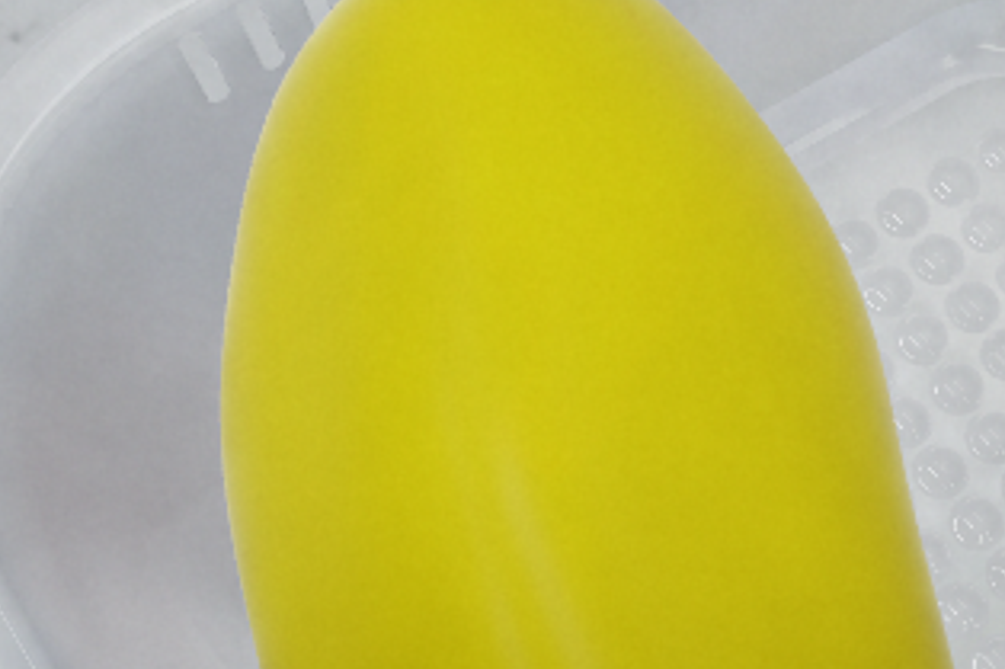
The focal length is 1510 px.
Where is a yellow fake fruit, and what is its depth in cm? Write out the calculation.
Position in the image: (516, 216)
Opposite edges: (243, 593), (902, 450)
Apparent size = sqrt((902 - 243)^2 + (593 - 450)^2) = 674 px
Physical size ≈ 5.2 cm
Distance = focal length * physical size / apparent size = 1510 * 5.2 / 674 = 11.6 cm
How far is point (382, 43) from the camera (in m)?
0.121
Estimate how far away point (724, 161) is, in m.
0.120
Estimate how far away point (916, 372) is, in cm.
40.8
